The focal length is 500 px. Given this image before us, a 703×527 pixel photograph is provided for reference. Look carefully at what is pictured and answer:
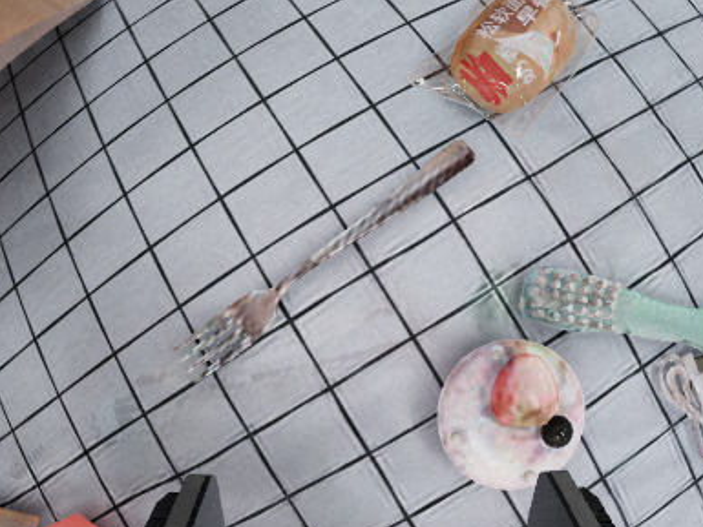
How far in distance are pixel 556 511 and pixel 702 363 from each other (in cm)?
17.7

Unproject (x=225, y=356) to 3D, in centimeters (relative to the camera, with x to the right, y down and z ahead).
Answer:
(-6.3, 4.6, 24.3)

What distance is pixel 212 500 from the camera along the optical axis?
0.113 metres

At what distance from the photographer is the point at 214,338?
0.246 metres

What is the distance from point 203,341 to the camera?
24.4 cm

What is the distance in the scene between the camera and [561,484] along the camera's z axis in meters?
0.109

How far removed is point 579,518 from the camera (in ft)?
0.315

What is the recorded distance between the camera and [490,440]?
193 millimetres

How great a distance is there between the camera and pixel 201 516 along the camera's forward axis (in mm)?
103

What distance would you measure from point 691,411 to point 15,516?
0.390m

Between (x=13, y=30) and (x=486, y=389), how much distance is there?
223 millimetres

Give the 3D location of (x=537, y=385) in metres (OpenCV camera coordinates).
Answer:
(0.073, 0.046, 0.182)

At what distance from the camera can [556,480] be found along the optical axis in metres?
0.111

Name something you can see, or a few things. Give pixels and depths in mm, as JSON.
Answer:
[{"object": "mint-green bristled utensil", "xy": [546, 303], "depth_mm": 228}, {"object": "bread roll", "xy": [506, 68], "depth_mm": 221}, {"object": "fork", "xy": [459, 155], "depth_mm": 253}, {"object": "pink cake", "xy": [482, 423], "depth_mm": 195}]
